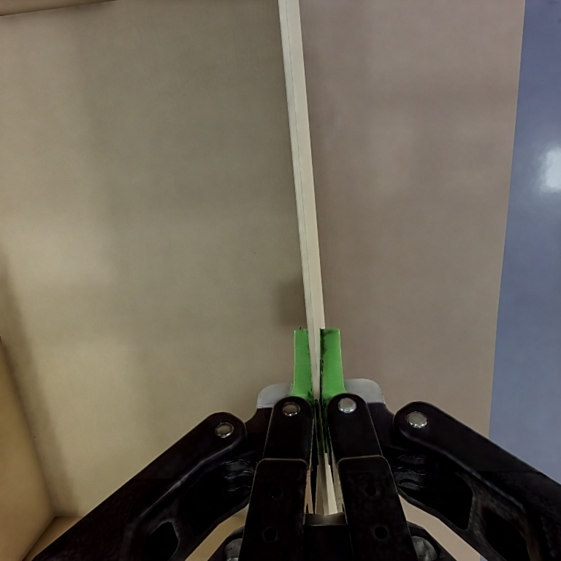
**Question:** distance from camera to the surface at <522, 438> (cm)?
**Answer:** about 125.5 centimetres

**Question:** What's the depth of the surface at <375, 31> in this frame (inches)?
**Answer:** about 9.1 inches

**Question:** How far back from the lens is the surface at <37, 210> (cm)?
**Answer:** about 24.0 centimetres

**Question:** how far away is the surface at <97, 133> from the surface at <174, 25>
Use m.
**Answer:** about 0.068 metres

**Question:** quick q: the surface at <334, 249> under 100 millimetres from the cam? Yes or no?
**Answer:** no

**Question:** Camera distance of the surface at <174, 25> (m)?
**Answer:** about 0.206 metres

